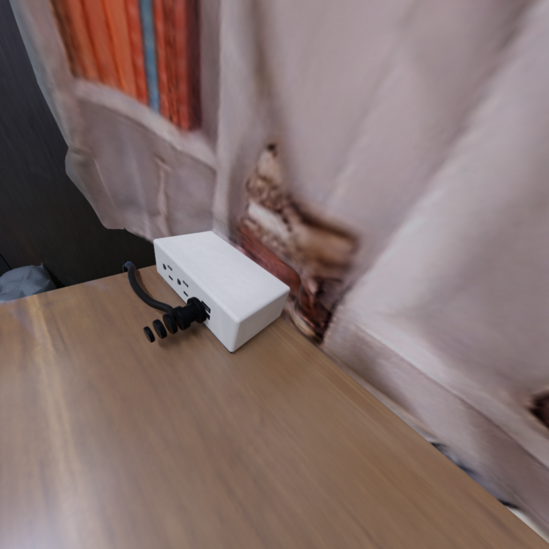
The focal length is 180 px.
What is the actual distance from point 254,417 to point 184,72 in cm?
31.5

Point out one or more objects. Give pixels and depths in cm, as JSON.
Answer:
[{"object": "white power outlet box", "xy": [190, 273], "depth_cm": 16.3}]

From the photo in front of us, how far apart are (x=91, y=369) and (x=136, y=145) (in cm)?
27.8

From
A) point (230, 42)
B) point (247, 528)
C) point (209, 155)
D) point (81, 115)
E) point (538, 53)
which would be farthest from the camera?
point (81, 115)

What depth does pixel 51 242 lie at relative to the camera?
3.244ft

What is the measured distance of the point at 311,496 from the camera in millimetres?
106

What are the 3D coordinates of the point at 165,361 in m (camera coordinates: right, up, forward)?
(-0.087, -0.069, 0.145)

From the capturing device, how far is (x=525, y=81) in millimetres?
70

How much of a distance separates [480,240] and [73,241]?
159.7cm

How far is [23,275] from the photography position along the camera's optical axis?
2.941 ft

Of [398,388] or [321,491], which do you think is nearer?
[321,491]

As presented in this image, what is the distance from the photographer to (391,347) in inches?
5.26

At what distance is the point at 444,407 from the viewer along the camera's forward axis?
0.430ft

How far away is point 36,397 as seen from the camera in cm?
11.2

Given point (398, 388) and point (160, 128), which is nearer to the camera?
point (398, 388)

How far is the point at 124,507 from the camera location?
89 millimetres

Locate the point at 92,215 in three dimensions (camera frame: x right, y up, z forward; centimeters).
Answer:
(-105.0, 33.9, 104.9)

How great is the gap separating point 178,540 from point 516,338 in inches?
7.55
